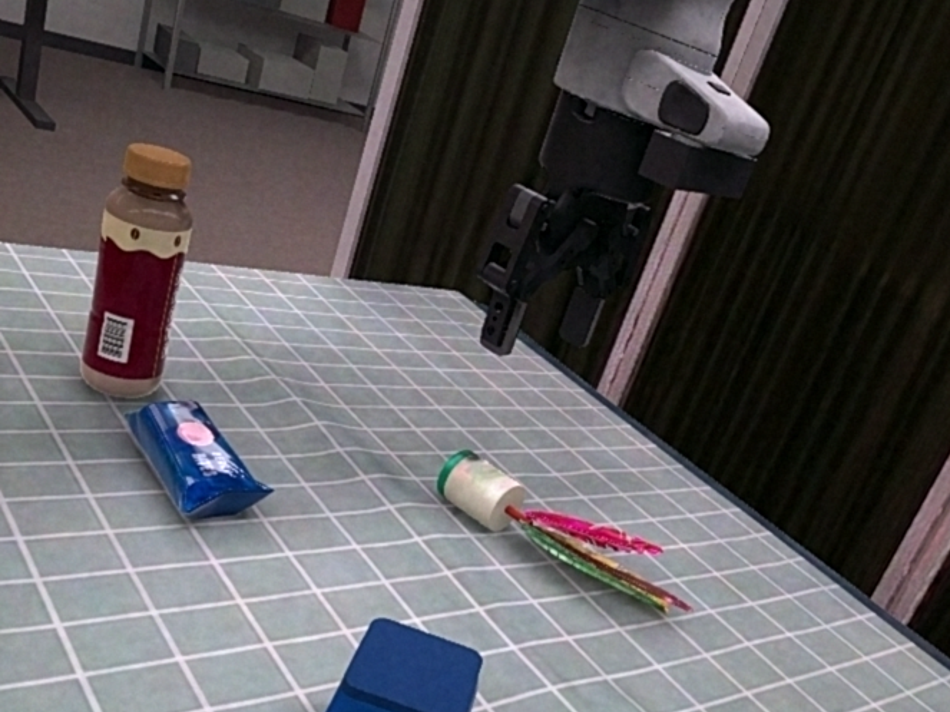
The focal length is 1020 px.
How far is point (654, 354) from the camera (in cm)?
134.5
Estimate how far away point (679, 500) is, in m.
0.884
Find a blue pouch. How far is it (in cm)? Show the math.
Position in the image: (174, 436)
Edge pixels: (160, 478), (223, 436)
Apparent size = √((223 - 160)² + (478 - 436)²) = 76 px
True size ≈ 4.8 cm
Depth = focal length × true size / apparent size = 1020 × 4.8 / 76 = 64.4 cm
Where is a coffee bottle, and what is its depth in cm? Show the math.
Position in the image: (148, 291)
Edge pixels: (113, 395), (154, 186)
Apparent size = √((154 - 113)² + (395 - 186)²) = 213 px
True size ≈ 14.9 cm
Depth = focal length × true size / apparent size = 1020 × 14.9 / 213 = 71.4 cm
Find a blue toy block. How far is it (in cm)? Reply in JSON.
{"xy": [394, 698], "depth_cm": 43.8}
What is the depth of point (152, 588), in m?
0.546
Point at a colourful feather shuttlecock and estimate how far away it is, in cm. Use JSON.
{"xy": [496, 490], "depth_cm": 70.6}
